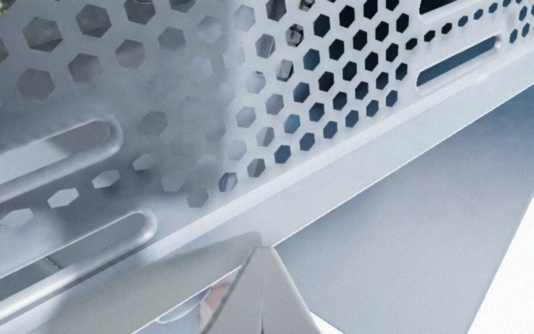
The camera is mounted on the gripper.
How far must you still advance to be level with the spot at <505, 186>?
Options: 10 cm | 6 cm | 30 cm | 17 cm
30 cm

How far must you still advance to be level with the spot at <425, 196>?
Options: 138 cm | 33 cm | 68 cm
33 cm

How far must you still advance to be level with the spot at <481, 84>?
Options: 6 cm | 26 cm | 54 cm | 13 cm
6 cm

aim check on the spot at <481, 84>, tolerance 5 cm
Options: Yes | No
No

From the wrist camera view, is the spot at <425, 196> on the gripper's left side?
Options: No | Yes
No

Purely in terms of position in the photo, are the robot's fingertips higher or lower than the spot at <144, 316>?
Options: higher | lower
higher

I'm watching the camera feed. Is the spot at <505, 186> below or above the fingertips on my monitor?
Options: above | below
above

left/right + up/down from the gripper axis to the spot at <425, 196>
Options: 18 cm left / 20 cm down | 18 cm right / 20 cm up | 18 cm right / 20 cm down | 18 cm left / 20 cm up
18 cm right / 20 cm down

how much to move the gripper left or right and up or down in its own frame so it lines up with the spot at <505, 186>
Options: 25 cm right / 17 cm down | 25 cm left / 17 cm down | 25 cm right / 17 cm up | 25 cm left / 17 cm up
25 cm right / 17 cm down

